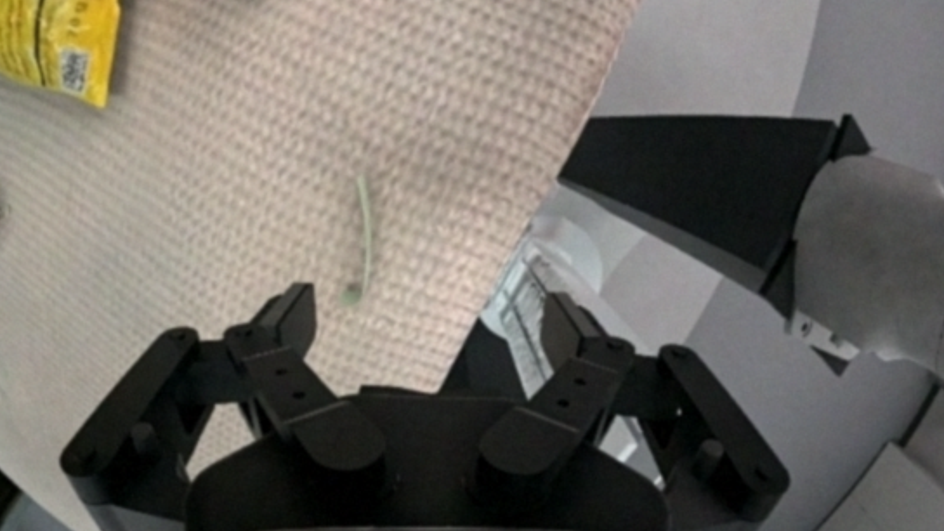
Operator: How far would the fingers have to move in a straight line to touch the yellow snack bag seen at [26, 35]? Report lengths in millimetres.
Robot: about 294 mm
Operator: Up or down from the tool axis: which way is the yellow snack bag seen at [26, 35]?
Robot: up
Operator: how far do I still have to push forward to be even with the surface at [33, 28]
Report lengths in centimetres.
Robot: about 3.5 cm
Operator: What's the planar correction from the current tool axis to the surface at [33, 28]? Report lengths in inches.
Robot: left by 9.6 in, then up by 6.0 in
